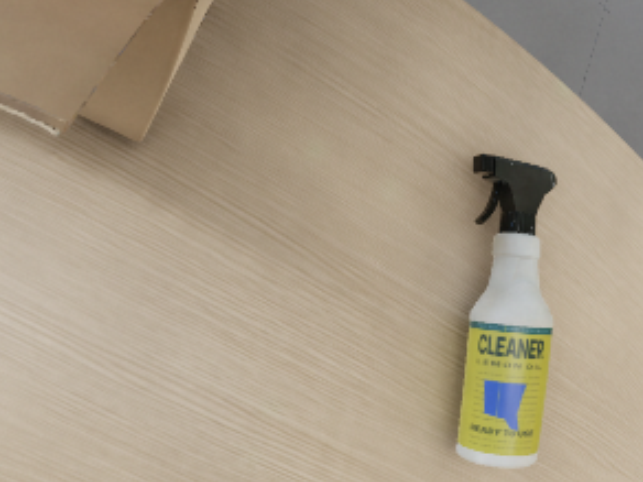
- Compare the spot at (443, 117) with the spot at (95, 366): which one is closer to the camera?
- The spot at (95, 366)
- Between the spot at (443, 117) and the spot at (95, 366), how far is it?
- 0.342 m
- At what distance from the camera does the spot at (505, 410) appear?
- 0.458 m
